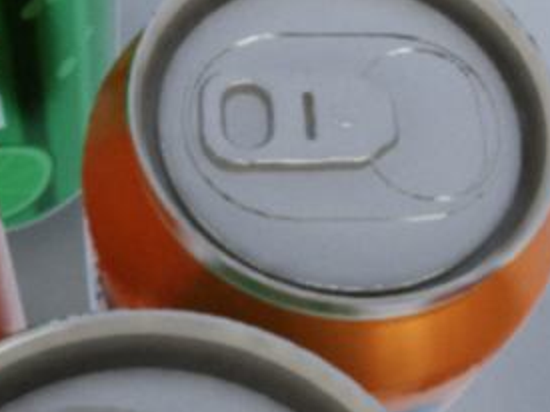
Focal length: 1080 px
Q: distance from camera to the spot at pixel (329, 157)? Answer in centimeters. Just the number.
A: 13.3
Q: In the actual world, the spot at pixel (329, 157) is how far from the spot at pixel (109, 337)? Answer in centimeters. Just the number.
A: 4.9
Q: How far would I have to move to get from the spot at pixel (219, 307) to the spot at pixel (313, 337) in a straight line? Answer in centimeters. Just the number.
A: 1.2
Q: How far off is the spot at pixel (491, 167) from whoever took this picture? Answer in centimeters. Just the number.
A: 13.7
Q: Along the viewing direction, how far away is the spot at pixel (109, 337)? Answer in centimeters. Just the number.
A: 9.2
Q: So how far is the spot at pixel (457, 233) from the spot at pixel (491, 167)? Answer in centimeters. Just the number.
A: 1.1
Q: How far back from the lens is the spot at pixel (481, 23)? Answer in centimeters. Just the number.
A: 14.6
